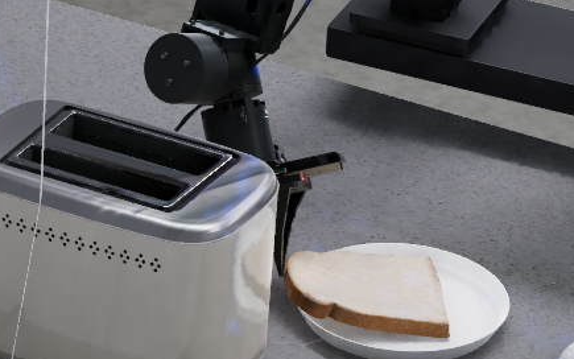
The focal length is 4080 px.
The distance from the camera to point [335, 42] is 3.8 m.
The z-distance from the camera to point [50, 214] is 3.3 m.
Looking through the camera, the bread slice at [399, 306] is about 3.5 m away.
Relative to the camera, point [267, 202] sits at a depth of 3.4 m.
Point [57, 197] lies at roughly 3.3 m from the camera.
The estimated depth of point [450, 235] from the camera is 3.7 m.
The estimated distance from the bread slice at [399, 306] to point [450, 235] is 0.2 m.
